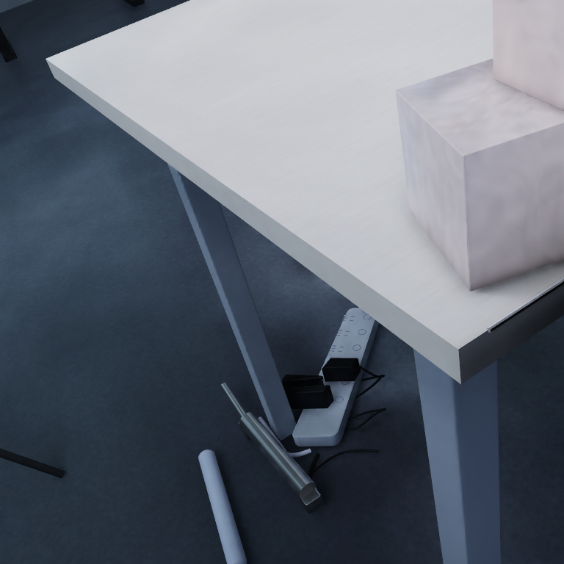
Query: Could you estimate how much farther pixel (544,375) is from the camera than pixel (493,371)? Reply in plain English.
Result: By about 0.745m.
Query: Measure the straight-line distance from pixel (101,189) to the wooden cube near (478,202). Reply in plain English.
Result: Just about 1.981m.
Query: Relative to the camera, is the wooden cube near (478,202) nearer than pixel (404,15)?
Result: Yes.
Query: Along the viewing direction, how far away is pixel (101,189)? Reply in plain English.
Result: 2.126m, roughly.
Query: what depth is pixel (265,23) at
Reply in plain English.
Result: Maybe 0.700m.
Query: Which is farther out, pixel (438,122) or pixel (197,71)? Reply in plain English.
Result: Pixel (197,71), by depth.
